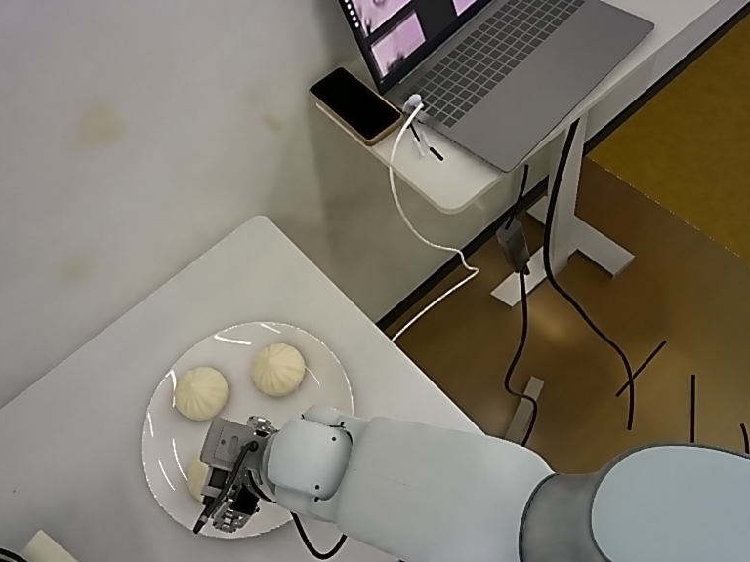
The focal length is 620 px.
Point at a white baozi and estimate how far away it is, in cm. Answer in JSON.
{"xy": [273, 368], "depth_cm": 90.0}
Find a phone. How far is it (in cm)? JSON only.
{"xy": [354, 112], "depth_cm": 96.7}
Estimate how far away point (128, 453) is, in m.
0.930
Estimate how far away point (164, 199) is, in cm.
96.2
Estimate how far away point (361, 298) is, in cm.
159.6
